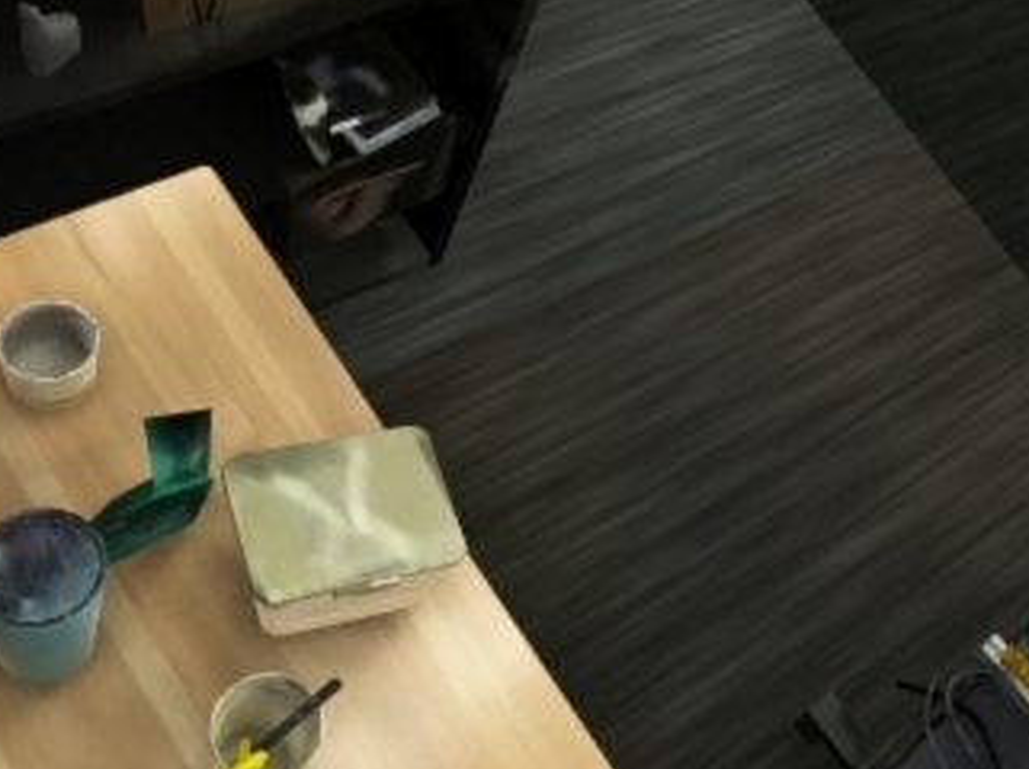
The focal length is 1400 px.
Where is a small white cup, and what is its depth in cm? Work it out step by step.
Position in the image: (40, 354)
Opposite edges: (46, 301), (46, 409)
Apparent span = 409 − 301 = 108 px
True span ≈ 9.0 cm
Distance = focal length × true span ÷ apparent span = 1400 × 9.0 ÷ 108 = 116.7 cm
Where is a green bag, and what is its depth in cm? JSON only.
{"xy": [181, 475], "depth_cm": 101.5}
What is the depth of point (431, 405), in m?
2.45
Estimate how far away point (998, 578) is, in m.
2.68
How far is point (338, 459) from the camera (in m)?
1.07
